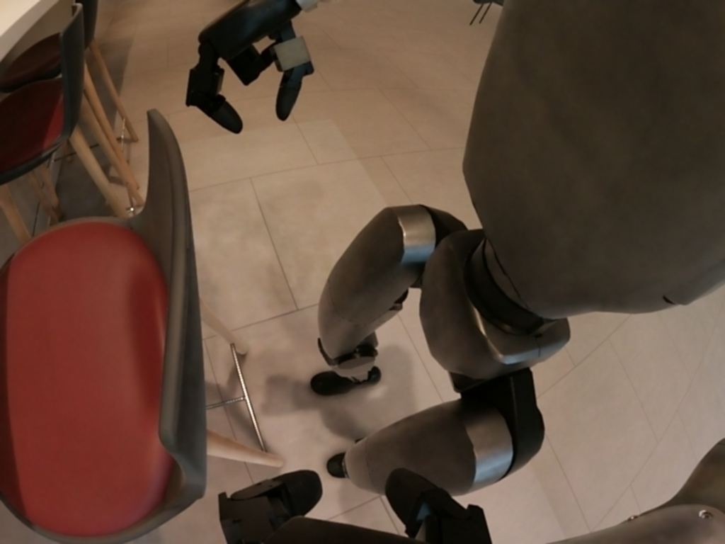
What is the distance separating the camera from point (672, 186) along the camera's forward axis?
0.08m

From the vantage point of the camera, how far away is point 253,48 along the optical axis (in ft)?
0.93

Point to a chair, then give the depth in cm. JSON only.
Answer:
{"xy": [35, 109], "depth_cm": 47.3}

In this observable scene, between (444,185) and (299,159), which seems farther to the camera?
(444,185)

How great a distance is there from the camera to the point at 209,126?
1.40 m

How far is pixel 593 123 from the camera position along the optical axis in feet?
0.33

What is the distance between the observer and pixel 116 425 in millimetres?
264

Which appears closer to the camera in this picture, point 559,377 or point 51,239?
point 51,239

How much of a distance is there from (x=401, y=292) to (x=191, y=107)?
163.7 cm

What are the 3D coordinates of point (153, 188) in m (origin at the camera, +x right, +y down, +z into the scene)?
(-0.228, -0.091, 0.321)

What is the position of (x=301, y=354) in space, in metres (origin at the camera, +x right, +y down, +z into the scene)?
(-0.178, 0.240, 0.971)

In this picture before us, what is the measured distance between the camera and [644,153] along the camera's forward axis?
0.09m

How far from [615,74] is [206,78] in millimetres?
287

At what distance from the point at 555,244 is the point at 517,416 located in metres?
0.18

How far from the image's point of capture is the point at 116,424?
0.26m

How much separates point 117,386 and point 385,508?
2.595 ft

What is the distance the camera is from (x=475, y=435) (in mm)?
253

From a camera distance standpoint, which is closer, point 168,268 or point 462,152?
point 168,268
